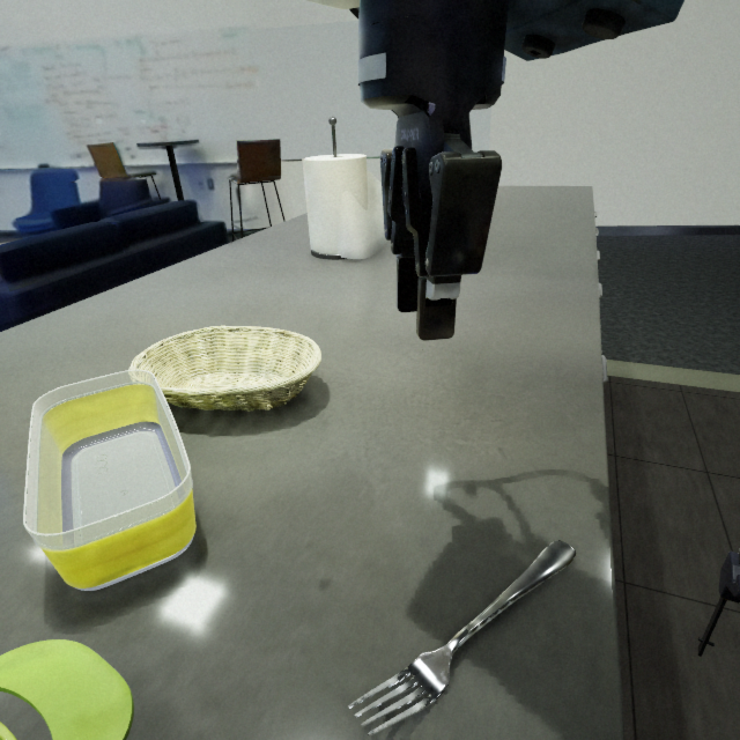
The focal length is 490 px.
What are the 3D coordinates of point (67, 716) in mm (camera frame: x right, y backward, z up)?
(-129, -208, -148)

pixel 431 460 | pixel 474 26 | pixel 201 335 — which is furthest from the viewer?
pixel 201 335

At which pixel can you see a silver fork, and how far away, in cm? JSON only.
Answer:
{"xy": [436, 670], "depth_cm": 29.7}

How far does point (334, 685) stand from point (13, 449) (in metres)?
0.45

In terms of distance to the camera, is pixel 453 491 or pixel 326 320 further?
pixel 326 320

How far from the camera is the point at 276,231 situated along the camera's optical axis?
1471 mm

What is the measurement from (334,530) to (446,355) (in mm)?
346

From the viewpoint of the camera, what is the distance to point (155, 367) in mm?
620

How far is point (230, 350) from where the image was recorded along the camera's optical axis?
25.85 inches

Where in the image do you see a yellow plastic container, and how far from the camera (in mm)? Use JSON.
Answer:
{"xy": [142, 446], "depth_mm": 518}

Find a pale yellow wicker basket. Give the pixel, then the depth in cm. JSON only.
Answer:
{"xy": [187, 392], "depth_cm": 52.1}

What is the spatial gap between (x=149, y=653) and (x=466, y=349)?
20.42 inches

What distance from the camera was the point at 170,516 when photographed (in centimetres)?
35.9

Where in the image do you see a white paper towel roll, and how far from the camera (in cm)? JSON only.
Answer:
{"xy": [334, 209], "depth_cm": 110.9}

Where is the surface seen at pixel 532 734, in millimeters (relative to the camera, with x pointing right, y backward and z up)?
(89, -268, -201)

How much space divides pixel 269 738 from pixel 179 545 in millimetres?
157

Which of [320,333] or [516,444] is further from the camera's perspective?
[320,333]

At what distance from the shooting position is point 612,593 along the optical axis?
1.122 ft

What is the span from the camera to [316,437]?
0.52m

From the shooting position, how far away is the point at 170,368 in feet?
2.09

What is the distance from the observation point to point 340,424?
542 millimetres
